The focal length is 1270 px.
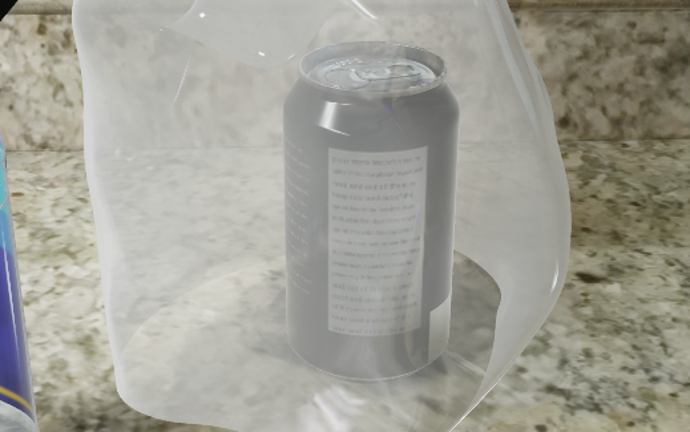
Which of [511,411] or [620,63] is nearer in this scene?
[511,411]

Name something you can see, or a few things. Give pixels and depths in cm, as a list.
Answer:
- clear plastic bag (275, 110): 39.5 cm

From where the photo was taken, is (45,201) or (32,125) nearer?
(45,201)

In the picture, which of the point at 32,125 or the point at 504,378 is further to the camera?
the point at 32,125

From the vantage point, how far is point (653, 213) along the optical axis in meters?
0.635

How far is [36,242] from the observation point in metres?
0.602

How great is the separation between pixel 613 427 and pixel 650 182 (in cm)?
22.6

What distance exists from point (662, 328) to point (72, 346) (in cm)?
24.6

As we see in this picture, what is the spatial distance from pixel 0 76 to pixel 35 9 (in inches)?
1.72

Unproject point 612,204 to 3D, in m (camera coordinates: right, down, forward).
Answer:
(0.136, -0.006, 0.644)

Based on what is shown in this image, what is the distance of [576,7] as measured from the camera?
0.677 m

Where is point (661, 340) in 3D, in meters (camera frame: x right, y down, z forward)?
(0.132, 0.052, 0.527)

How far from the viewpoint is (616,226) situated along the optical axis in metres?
0.621

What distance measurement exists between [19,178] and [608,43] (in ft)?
1.059

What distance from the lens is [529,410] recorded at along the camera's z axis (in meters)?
0.482

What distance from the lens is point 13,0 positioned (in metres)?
0.351

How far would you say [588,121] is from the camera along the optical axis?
0.712 m

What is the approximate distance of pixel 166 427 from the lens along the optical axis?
47.1 centimetres
